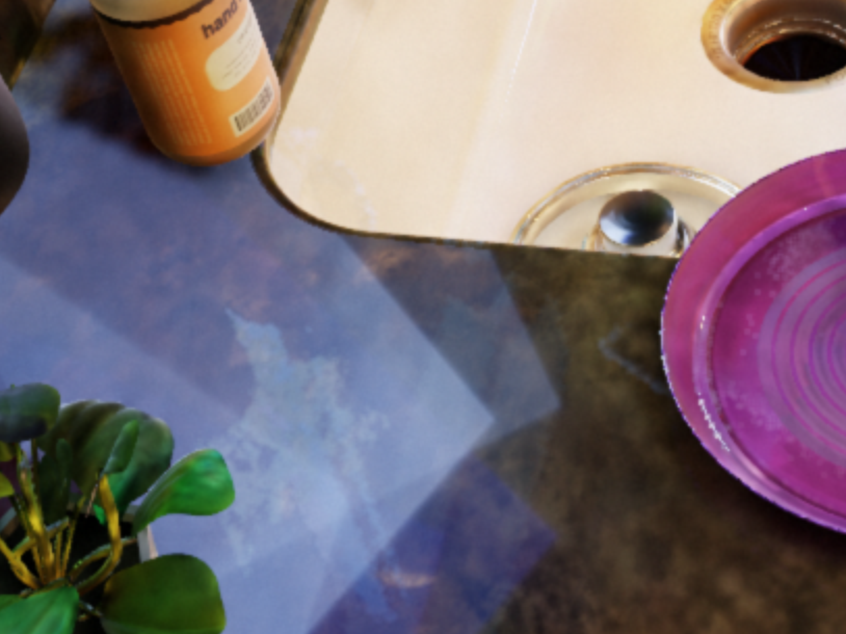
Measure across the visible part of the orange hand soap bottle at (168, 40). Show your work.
Physical size ≈ 6.5 cm
Edge pixels: (116, 61), (251, 7)
Size in pixels = √((251 - 116)² + (61 - 7)²) = 145 px
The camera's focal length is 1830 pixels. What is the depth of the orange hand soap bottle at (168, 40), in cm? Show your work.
Depth = focal length × physical size / size in pixels = 1830 × 6.5 / 145 = 82.0 cm
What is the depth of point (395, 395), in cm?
75.6
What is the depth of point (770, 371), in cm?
71.3
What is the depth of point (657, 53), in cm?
115.9
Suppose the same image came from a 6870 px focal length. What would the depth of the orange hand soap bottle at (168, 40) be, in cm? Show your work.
Depth = focal length × physical size / size in pixels = 6870 × 6.5 / 145 = 308.0 cm
